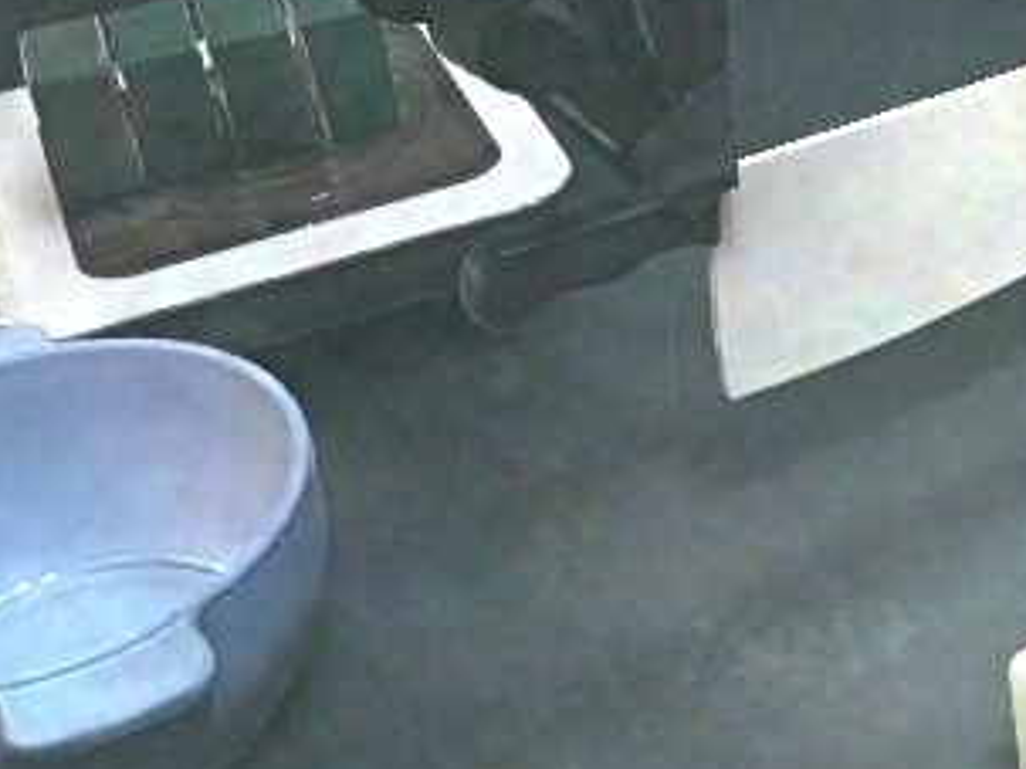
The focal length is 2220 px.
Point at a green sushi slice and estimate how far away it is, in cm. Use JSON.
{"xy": [171, 116], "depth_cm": 58.1}
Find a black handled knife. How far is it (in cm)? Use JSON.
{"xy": [861, 245], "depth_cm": 47.5}
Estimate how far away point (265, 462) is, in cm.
48.9
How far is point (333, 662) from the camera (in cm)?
48.5
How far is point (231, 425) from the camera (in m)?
0.49
